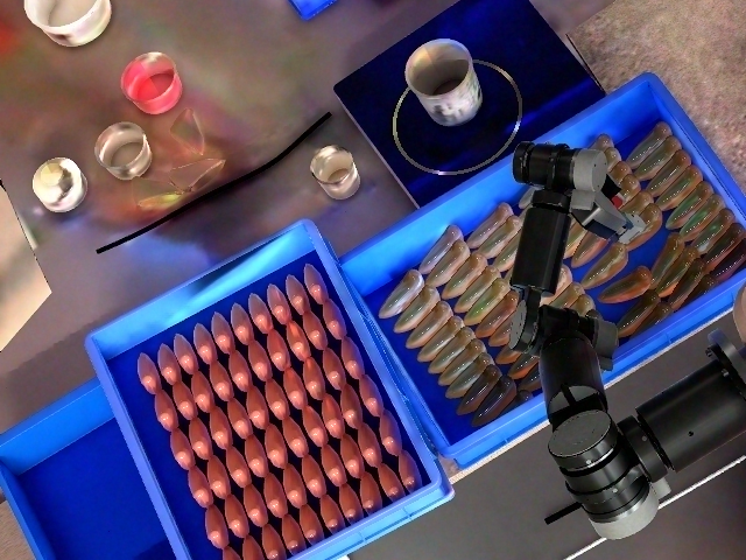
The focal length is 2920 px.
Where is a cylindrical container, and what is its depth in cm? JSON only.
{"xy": [454, 96], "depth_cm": 462.8}
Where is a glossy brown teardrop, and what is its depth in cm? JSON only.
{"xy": [452, 347], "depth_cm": 452.4}
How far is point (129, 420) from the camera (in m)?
4.520
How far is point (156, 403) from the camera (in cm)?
451.5
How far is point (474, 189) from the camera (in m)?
4.596
